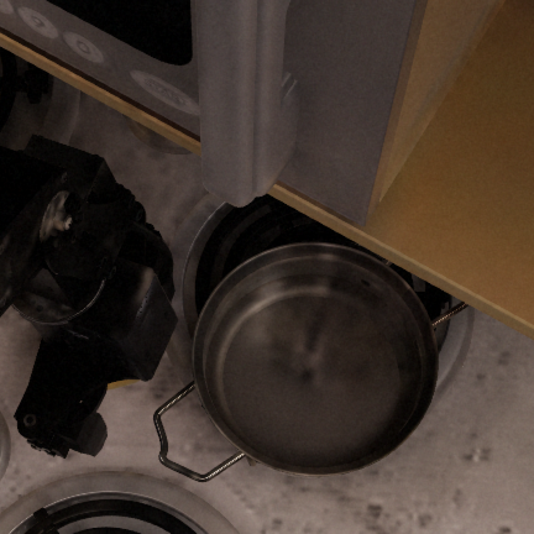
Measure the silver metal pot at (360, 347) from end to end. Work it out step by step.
True span ~ 9.6 cm
Edges: (195, 326), (416, 427)
Span in pixels = sqrt((416 - 195)**2 + (427 - 326)**2) = 243 px
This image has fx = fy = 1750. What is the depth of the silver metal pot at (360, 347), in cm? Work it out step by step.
Distance = focal length * true span / span in pixels = 1750 * 9.6 / 243 = 69.1 cm
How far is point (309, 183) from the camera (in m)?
0.508
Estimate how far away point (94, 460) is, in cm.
74.3
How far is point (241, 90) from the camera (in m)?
0.410
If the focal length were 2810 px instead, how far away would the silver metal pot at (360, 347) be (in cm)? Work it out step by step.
Distance = focal length * true span / span in pixels = 2810 * 9.6 / 243 = 111.0 cm
